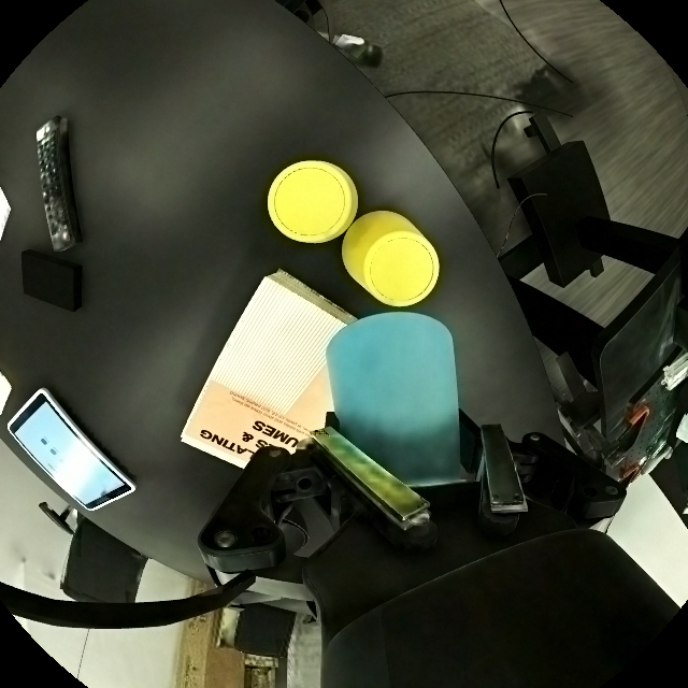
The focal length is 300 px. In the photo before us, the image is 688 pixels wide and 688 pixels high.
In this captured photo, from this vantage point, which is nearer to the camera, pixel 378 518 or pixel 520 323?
pixel 378 518

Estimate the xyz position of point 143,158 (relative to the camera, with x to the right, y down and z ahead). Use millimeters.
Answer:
(-203, -188, 209)

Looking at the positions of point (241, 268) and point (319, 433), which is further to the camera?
point (241, 268)

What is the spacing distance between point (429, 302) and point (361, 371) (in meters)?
0.19

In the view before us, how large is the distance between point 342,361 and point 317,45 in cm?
28.7

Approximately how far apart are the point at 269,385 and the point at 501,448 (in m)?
0.24

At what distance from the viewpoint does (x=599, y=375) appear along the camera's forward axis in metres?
0.25

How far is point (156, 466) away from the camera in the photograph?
40.9 centimetres

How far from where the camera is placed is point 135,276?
26.6 cm

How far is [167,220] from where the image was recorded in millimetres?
243

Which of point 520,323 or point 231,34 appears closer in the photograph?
point 231,34

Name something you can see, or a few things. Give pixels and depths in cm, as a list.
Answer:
- tablet (68, 467): 35.3 cm
- yellow cup (317, 211): 17.9 cm
- black rectangular box (38, 277): 23.0 cm

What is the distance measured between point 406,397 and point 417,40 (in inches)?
47.26

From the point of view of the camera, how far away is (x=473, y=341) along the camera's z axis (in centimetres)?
32.3

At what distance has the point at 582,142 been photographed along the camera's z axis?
24.00 inches

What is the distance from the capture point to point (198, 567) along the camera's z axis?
0.65m

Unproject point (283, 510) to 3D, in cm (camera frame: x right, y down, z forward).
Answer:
(-2.4, 6.6, 10.3)

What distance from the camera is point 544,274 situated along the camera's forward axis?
1.03m
